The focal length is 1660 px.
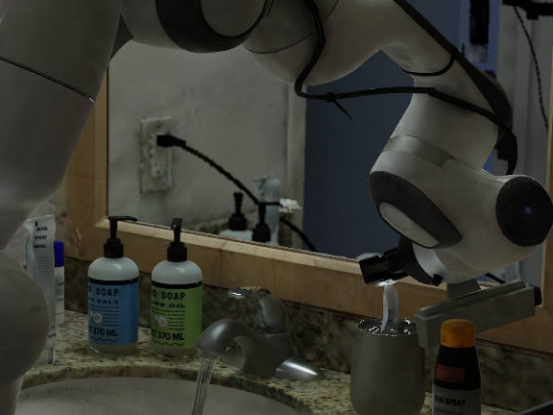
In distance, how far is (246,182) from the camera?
222.8 cm

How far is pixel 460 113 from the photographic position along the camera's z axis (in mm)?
1657

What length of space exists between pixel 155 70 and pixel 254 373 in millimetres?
459

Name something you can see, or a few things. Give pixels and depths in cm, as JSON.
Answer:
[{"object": "green soap pump bottle", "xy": [183, 277], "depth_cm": 217.3}, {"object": "blue soap pump bottle", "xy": [108, 326], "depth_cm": 219.6}, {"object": "tap handle", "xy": [266, 303], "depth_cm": 211.8}]

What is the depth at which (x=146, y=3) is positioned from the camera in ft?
4.445

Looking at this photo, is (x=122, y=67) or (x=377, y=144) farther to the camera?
(x=122, y=67)

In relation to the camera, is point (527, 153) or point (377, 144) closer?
point (527, 153)

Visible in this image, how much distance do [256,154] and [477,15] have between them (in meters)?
0.386

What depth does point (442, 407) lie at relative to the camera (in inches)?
64.78

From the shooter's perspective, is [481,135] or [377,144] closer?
[481,135]

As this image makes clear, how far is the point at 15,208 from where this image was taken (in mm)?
1361

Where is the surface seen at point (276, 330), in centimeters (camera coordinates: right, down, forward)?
(-0.1, 15.9, 213.9)

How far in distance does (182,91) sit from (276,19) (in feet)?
2.704

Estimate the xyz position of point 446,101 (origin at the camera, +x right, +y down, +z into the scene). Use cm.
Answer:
(16.9, -10.5, 164.7)

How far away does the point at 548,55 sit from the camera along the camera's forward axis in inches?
75.91

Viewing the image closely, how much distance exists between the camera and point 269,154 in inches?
86.55

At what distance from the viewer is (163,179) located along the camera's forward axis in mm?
2319

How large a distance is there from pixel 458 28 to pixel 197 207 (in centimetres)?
48.8
